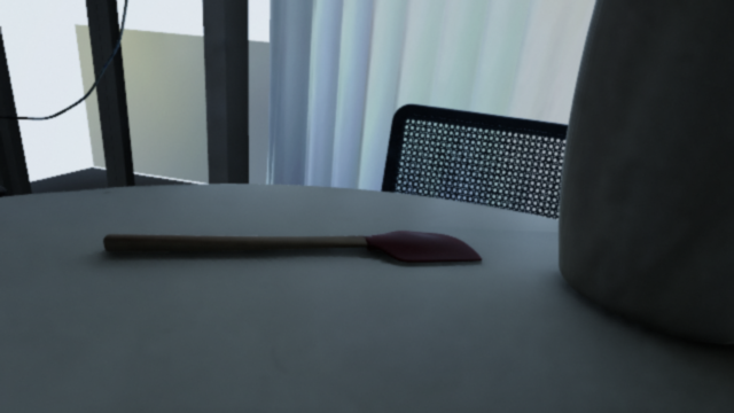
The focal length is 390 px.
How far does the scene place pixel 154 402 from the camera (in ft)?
0.610

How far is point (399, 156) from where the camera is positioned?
939 millimetres

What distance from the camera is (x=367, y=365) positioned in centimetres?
22.2

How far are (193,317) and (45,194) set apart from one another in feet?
1.030

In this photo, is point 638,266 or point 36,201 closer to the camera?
point 638,266

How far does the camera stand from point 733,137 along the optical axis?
0.749 ft

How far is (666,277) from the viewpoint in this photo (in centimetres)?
26.3

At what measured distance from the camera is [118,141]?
151.2 centimetres

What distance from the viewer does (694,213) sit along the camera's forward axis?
0.811ft

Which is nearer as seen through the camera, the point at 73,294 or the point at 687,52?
the point at 687,52

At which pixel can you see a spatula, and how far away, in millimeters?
(436, 249), 367 millimeters

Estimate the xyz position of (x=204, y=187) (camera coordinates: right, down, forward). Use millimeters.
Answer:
(-209, -24, 498)

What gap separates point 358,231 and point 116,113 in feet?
4.858

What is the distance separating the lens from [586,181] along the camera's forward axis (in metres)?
0.298

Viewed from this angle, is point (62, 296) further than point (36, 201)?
No

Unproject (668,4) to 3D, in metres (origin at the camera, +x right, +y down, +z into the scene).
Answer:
(0.187, -0.125, 0.239)

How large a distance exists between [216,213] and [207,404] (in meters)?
0.260

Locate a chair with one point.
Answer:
[493, 121]

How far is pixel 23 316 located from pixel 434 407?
250 millimetres
